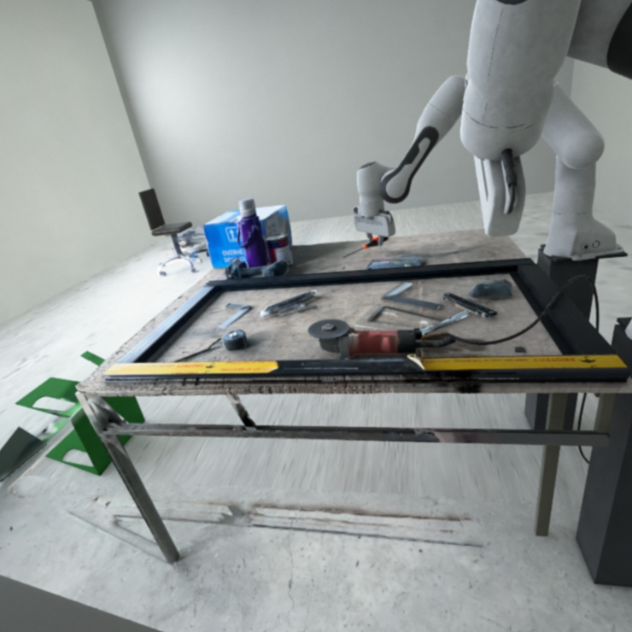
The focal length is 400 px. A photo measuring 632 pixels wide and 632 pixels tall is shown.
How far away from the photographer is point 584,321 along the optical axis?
0.920 m

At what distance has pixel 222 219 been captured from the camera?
1820 millimetres

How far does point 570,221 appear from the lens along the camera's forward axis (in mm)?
1304

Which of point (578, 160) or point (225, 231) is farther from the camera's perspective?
point (225, 231)

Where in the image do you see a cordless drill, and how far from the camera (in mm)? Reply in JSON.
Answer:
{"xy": [241, 267], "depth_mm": 1610}

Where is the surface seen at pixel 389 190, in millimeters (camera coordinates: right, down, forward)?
(241, -415, 1350)

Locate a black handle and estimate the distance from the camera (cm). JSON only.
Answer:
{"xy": [476, 311], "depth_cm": 107.9}

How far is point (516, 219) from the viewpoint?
47.2cm

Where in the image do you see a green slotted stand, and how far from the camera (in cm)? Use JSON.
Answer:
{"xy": [77, 436], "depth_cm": 210.8}

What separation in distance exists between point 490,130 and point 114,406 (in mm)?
2005

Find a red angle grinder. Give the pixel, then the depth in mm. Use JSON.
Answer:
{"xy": [349, 343], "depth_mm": 955}

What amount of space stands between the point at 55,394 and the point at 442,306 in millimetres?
1793

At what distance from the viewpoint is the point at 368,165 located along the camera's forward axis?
141.6cm

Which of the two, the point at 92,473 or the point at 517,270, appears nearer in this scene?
the point at 517,270

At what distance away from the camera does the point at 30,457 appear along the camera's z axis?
79.27 inches

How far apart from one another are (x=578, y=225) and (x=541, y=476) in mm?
784

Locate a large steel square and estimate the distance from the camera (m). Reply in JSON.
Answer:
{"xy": [400, 289], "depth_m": 1.283}

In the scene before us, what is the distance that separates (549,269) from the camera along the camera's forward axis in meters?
1.368

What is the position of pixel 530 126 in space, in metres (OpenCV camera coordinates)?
(0.223, -0.197, 0.426)

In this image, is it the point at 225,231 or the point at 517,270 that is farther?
the point at 225,231

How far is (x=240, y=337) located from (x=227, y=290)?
0.499 meters

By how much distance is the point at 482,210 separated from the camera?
1.688ft
